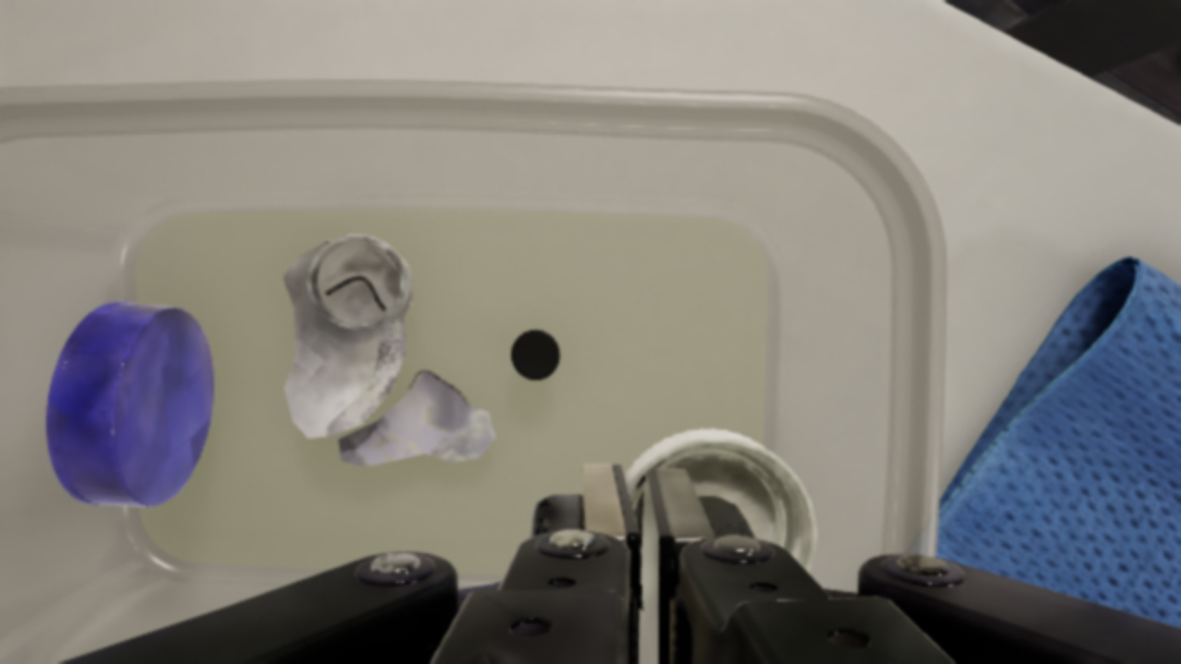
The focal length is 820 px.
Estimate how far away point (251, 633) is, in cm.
6.7
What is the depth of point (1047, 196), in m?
0.183
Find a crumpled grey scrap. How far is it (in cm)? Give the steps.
Location: (331, 397)
Opposite edges: (347, 236), (350, 429)
Apparent span = sqrt((350 - 347)**2 + (429 - 236)**2) = 193 px
Actual span ~ 4.0 cm
Distance = focal length * actual span / apparent span = 820 * 4.0 / 193 = 17.0 cm
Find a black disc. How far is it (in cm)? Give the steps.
Location: (536, 362)
Opposite edges: (511, 355), (560, 355)
Apparent span = 560 - 511 = 49 px
Actual span ~ 1.0 cm
Distance = focal length * actual span / apparent span = 820 * 1.0 / 49 = 16.7 cm
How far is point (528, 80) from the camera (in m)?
0.180
